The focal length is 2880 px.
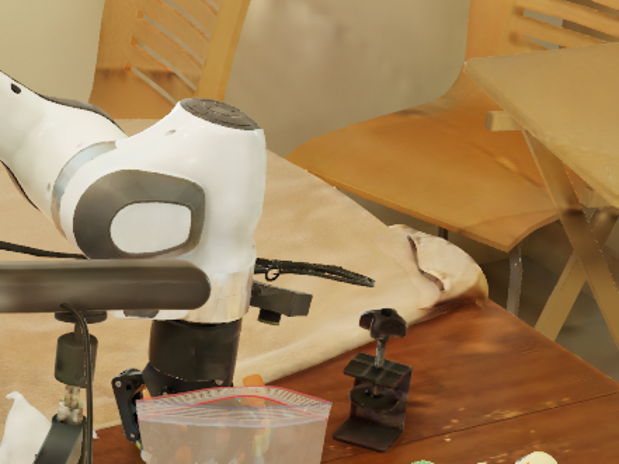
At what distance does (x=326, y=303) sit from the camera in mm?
2878

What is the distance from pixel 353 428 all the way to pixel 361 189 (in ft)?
5.082

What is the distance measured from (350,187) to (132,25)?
0.394 metres

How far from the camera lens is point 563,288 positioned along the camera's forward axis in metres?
4.086

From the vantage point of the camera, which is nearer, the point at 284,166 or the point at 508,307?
the point at 284,166

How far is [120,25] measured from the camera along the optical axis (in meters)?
4.216

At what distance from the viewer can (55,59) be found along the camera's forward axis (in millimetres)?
4229

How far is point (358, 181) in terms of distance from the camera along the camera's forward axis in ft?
13.768

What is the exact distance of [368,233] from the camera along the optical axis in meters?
3.052

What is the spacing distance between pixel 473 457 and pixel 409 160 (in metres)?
1.672

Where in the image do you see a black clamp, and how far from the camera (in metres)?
[381, 421], 2.658 metres

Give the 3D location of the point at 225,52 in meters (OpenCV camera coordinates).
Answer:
(-0.115, -0.245, 3.932)

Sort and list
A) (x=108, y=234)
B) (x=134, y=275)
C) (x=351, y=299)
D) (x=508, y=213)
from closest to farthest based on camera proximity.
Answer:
(x=134, y=275) < (x=108, y=234) < (x=351, y=299) < (x=508, y=213)

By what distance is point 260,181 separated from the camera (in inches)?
93.17

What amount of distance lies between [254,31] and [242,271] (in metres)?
2.060

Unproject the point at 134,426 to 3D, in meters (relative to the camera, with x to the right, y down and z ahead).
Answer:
(-0.151, 0.168, 2.476)

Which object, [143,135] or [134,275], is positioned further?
[143,135]

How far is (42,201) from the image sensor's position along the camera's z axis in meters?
2.366

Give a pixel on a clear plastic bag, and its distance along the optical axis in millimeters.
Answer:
(208, 446), 2347 millimeters
